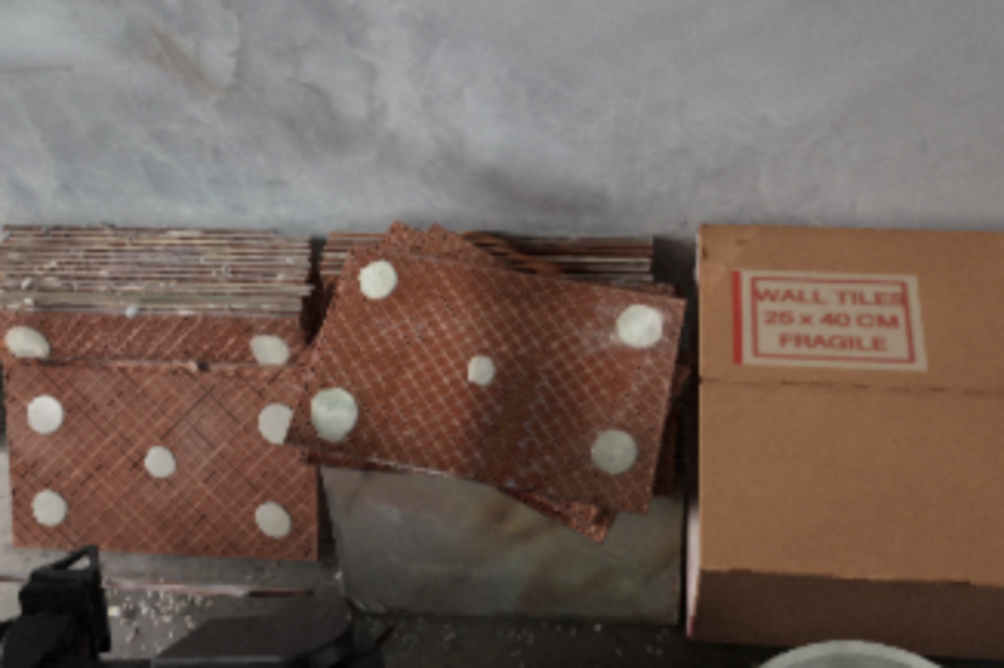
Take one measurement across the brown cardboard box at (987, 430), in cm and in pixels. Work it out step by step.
Actual span ≈ 47.4 cm
Endpoints: (981, 658), (993, 230)
Span in pixels = √((993 − 981)² + (658 − 230)²) = 428 px
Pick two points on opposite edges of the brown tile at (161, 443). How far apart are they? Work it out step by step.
Actual span ≈ 24.9 cm
Endpoints: (158, 553), (164, 360)
Span in pixels = √((164 − 158)² + (553 − 360)²) = 193 px
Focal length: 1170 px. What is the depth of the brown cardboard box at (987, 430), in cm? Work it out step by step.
Distance from the camera = focal length × actual span / span in pixels = 1170 × 47.4 / 428 = 129.6 cm
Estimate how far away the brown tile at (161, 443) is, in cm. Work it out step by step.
Distance from the camera = focal length × actual span / span in pixels = 1170 × 24.9 / 193 = 150.9 cm
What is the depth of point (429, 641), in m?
1.395
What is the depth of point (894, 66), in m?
1.140
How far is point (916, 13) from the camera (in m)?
1.081
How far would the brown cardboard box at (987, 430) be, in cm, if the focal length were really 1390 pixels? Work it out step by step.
Distance from the camera = focal length × actual span / span in pixels = 1390 × 47.4 / 428 = 153.9 cm
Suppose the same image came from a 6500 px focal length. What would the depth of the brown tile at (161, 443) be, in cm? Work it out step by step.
Distance from the camera = focal length × actual span / span in pixels = 6500 × 24.9 / 193 = 838.6 cm
